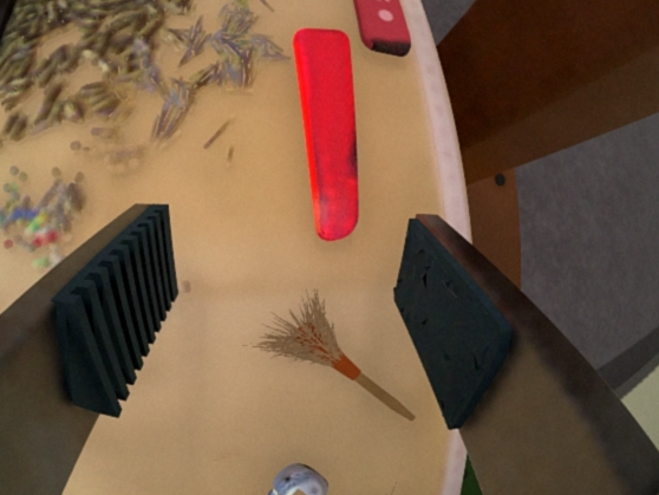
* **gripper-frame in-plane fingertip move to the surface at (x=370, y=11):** right by 3 centimetres, up by 7 centimetres
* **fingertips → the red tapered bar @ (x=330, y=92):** 7 centimetres
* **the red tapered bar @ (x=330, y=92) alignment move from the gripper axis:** right by 2 centimetres, up by 4 centimetres
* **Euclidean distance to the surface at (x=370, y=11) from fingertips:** 11 centimetres
